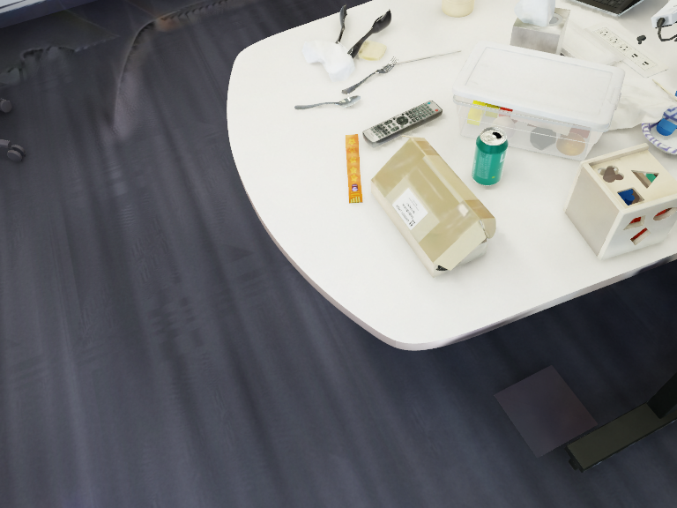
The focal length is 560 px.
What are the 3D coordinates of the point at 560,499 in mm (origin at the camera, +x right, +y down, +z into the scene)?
(606, 671, 1541)

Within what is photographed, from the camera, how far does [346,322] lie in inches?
75.46

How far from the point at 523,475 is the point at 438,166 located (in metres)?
0.97

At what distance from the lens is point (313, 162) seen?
4.327ft

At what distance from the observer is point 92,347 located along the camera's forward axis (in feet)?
6.35

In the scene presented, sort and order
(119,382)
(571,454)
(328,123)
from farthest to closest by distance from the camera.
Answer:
(119,382)
(571,454)
(328,123)

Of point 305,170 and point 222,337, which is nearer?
point 305,170

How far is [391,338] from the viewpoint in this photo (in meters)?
1.04

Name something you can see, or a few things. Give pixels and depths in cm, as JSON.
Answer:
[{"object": "brown box", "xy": [416, 182], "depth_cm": 113.4}, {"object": "wooden shape sorter cube", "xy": [604, 217], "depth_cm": 104.2}, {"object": "pale yellow block", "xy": [368, 47], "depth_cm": 154.7}, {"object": "plastic bin", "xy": [576, 148], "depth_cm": 122.5}, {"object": "green soda can", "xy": [491, 159], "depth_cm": 115.9}]

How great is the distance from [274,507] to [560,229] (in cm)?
108.2

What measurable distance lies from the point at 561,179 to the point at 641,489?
92.8 cm

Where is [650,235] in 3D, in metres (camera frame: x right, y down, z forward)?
(0.595, -0.035, 1.077)

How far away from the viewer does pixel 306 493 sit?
1.60m

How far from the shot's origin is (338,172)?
1294mm

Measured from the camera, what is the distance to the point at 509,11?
1.61 metres

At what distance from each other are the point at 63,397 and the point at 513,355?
146.2 centimetres

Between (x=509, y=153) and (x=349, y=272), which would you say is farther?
(x=509, y=153)

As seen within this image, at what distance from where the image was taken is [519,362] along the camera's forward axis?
1.78 metres
